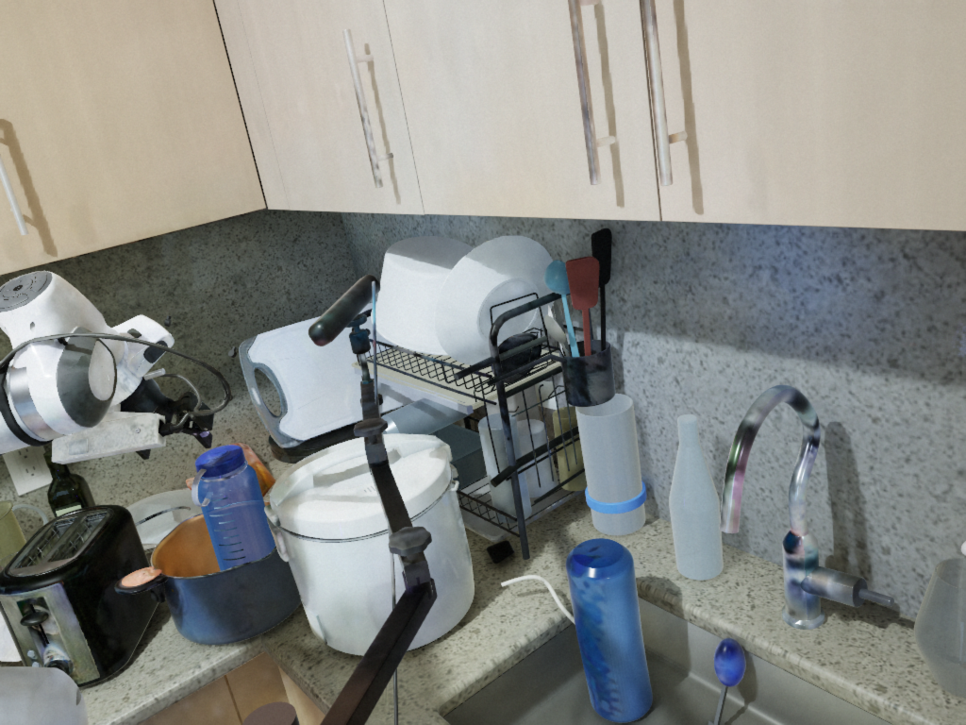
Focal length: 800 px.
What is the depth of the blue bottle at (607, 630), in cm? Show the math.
Physical span ≈ 8.9 cm
Edges: (577, 635), (641, 626)
Span in pixels = √((641 - 577)² + (635 - 626)²) = 65 px
Depth = focal length · physical span / span in pixels = 800 · 8.9 / 65 = 109.5 cm
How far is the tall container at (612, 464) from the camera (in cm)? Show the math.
Physical span ≈ 9.0 cm
Edges: (584, 469), (639, 461)
Span in pixels = √((639 - 584)² + (469 - 461)²) = 56 px
Depth = focal length · physical span / span in pixels = 800 · 9.0 / 56 = 128.6 cm
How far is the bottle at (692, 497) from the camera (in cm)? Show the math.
Physical span ≈ 6.9 cm
Edges: (668, 499), (717, 495)
Span in pixels = √((717 - 668)² + (499 - 495)²) = 49 px
Depth = focal length · physical span / span in pixels = 800 · 6.9 / 49 = 112.7 cm
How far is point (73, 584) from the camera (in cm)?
115.5
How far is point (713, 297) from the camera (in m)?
1.125
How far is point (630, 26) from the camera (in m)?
0.736
